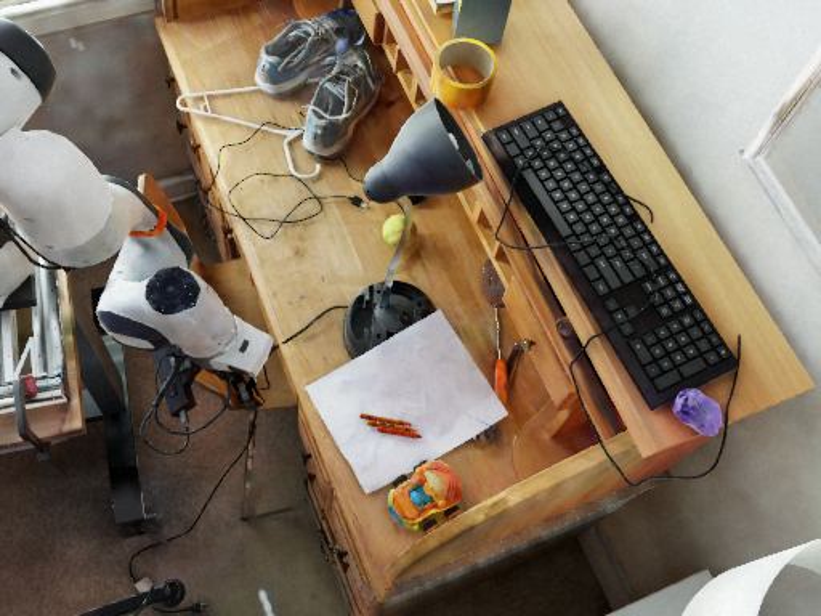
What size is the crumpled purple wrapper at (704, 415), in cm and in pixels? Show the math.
Real size ≈ 6.1 cm
Edge pixels: (678, 396), (719, 426)
Apparent size = √((719 − 678)² + (426 − 396)²) = 51 px
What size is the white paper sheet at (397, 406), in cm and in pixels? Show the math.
Real size ≈ 26.5 cm
Edge pixels: (336, 442), (474, 362)
Apparent size = √((474 − 336)² + (442 − 362)²) = 160 px
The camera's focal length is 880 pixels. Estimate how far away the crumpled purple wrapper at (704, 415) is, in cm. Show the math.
Depth = focal length × real size / apparent size = 880 × 6.1 / 51 = 105.3 cm
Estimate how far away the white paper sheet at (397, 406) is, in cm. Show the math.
Depth = focal length × real size / apparent size = 880 × 26.5 / 160 = 145.8 cm
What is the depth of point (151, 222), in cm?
117.5
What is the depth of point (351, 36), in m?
1.78
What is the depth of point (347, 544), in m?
1.46
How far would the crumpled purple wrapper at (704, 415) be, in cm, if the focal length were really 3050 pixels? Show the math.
Depth = focal length × real size / apparent size = 3050 × 6.1 / 51 = 364.8 cm
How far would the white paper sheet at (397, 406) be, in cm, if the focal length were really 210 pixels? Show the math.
Depth = focal length × real size / apparent size = 210 × 26.5 / 160 = 34.8 cm
